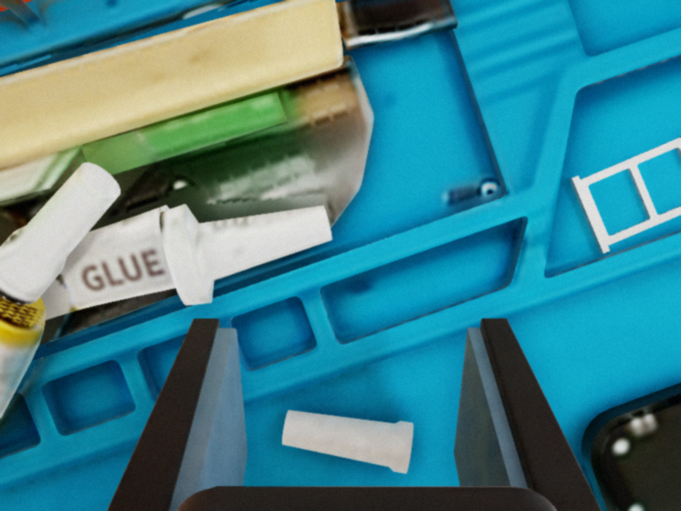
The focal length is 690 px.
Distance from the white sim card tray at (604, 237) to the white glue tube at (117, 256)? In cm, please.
Estimated: 9.5 cm.
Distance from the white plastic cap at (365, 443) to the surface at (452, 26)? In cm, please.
Estimated: 8.2 cm.
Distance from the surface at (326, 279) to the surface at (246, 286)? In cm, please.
Estimated: 1.7 cm.
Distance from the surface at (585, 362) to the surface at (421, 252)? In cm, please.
Estimated: 4.0 cm.
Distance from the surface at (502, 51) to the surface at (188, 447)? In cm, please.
Estimated: 9.6 cm.
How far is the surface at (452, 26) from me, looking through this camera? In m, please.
Around 0.132 m.
